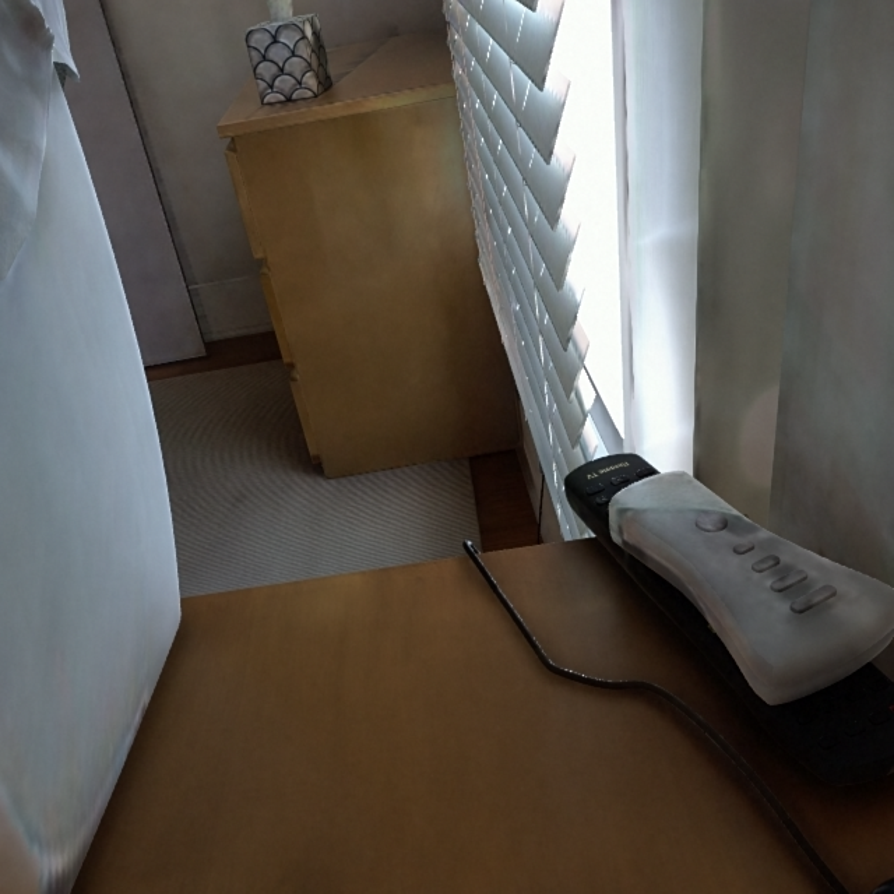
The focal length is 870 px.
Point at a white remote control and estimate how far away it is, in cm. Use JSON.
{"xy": [810, 641], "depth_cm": 32.0}
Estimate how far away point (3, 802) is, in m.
0.27
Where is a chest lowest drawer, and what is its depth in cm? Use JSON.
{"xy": [309, 439], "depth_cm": 184.2}
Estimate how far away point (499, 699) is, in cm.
38.0
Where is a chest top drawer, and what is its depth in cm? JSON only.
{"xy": [236, 178], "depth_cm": 154.9}
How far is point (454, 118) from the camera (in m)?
1.53
